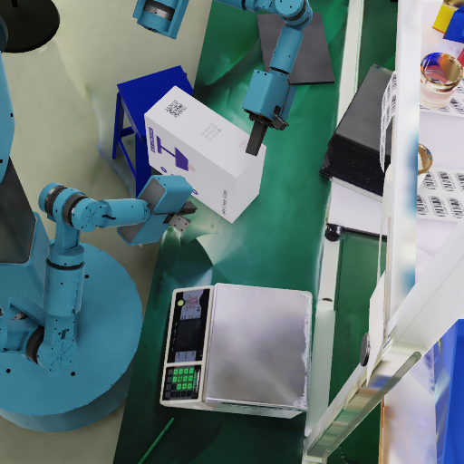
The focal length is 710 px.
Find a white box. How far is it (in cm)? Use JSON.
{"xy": [220, 148], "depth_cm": 160.1}
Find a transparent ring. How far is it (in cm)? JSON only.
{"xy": [454, 73], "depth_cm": 121.8}
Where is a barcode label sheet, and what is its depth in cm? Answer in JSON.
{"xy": [389, 111], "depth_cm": 125.8}
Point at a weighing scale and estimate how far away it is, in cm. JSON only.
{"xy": [251, 320], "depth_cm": 152.0}
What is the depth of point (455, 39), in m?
1.304
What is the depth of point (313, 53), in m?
2.011
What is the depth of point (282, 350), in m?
1.491
